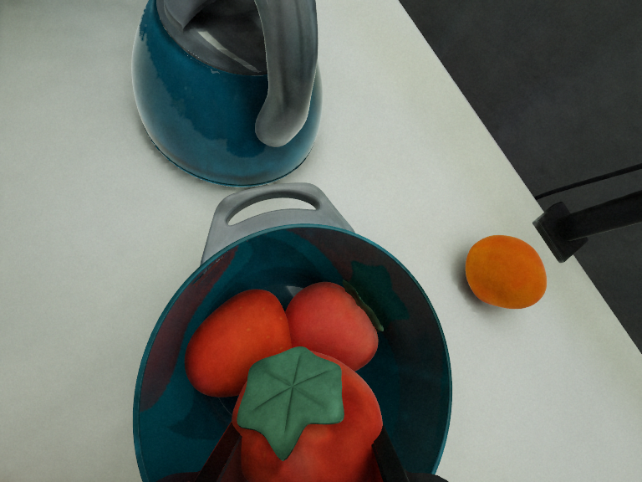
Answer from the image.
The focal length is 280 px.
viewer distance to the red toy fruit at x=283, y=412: 3.3 inches
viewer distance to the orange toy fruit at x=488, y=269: 7.8 inches
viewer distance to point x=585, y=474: 8.2 inches
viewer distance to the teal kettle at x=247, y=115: 5.8 inches
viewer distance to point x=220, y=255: 3.9 inches
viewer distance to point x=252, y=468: 3.3 inches
